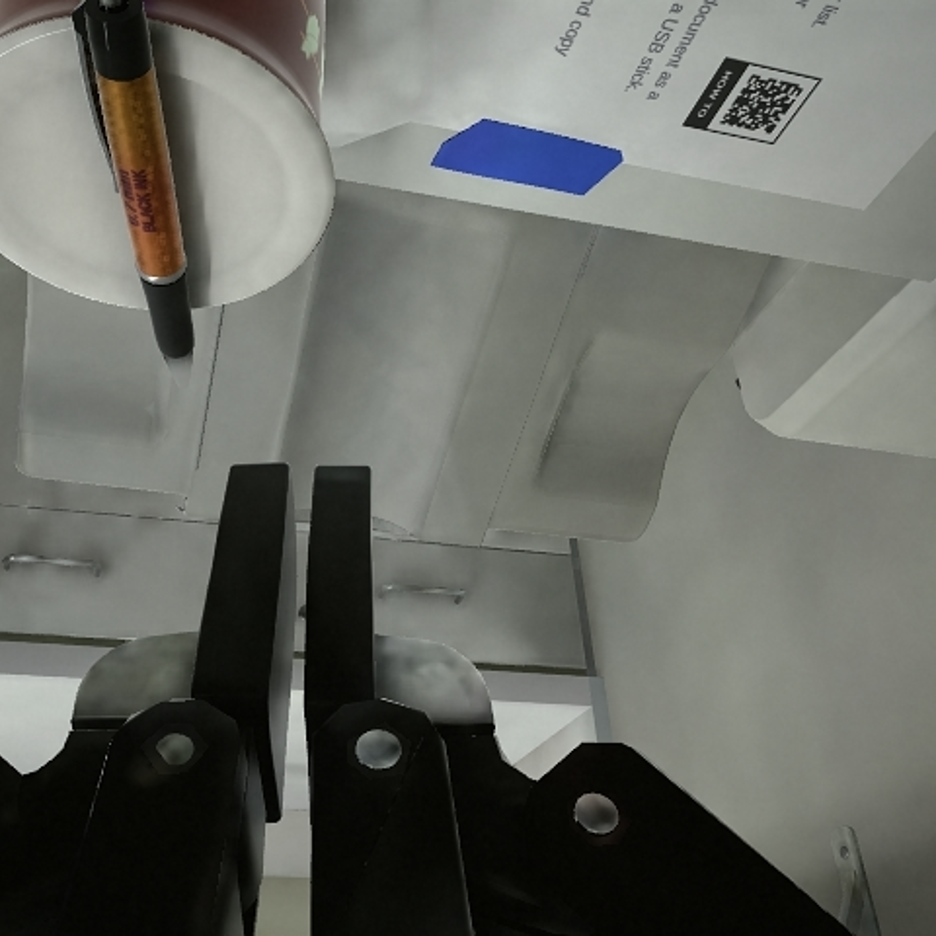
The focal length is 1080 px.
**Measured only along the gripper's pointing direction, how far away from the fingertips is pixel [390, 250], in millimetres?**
359 mm

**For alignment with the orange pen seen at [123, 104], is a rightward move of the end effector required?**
No

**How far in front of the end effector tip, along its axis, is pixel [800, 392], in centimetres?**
32.0 cm

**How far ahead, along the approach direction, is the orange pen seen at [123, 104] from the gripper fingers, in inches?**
4.5 in

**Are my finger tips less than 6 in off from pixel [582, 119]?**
No

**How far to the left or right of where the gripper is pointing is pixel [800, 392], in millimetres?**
Right 214 mm

